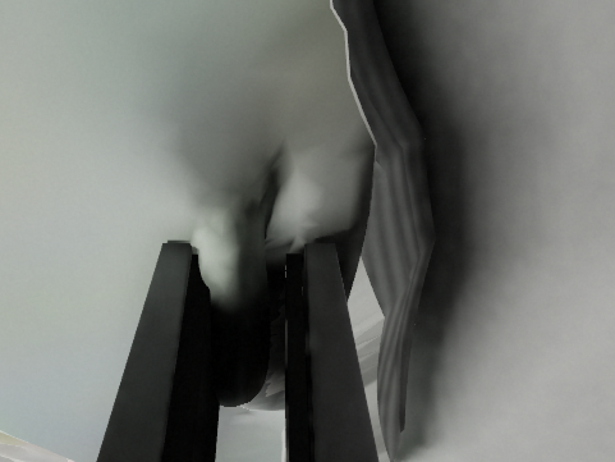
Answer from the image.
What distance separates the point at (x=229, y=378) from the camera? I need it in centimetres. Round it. Roughly 9 cm.
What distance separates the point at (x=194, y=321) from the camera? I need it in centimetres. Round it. Roughly 8 cm.
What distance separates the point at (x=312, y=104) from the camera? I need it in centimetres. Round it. Roughly 9 cm.
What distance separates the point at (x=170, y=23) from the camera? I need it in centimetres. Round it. Roughly 8 cm.
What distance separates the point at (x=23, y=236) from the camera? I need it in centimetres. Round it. Roughly 9 cm.
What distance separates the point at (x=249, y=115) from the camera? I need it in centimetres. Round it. Roughly 8 cm.
